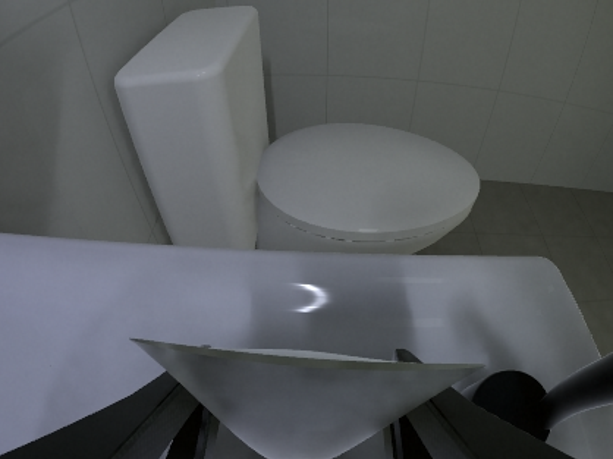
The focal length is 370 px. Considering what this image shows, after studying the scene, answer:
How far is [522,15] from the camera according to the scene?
89.6 cm

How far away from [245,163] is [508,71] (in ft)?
3.24

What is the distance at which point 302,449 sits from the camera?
0.243 feet

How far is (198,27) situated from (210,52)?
15.6 cm

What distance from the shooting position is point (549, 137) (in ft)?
4.03

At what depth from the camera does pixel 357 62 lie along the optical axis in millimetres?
1095

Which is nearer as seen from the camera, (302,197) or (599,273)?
(302,197)

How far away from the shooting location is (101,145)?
1.608 feet

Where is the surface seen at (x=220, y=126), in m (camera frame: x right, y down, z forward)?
(-0.127, -0.153, 0.525)

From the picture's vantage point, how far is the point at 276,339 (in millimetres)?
167

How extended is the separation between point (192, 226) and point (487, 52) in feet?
3.45

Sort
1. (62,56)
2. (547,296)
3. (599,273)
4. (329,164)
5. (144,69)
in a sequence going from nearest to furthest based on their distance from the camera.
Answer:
1. (547,296)
2. (62,56)
3. (144,69)
4. (329,164)
5. (599,273)

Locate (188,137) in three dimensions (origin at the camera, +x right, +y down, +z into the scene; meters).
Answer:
(-0.178, -0.140, 0.526)

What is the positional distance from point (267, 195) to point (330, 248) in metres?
0.17

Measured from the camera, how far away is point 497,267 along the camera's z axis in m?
0.18

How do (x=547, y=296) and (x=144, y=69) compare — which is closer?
(x=547, y=296)

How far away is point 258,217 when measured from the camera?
2.690ft
